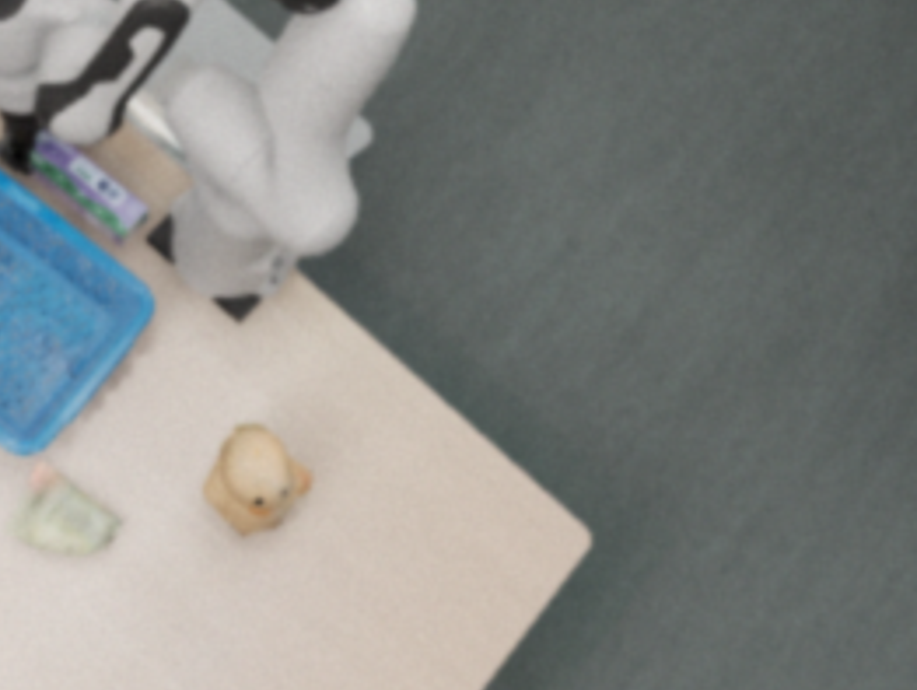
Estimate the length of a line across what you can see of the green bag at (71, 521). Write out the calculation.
Real size: about 12.9 cm
Edges: (21, 496), (111, 541)
Apparent size = sqrt((111 - 21)^2 + (541 - 496)^2) = 101 px
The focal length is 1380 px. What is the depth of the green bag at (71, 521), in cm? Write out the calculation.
Distance = focal length * real size / apparent size = 1380 * 12.9 / 101 = 176.3 cm
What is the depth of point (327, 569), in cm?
180.7
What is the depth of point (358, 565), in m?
1.815
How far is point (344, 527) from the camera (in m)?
1.824
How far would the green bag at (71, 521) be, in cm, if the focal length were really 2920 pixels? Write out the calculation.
Distance = focal length * real size / apparent size = 2920 * 12.9 / 101 = 373.0 cm
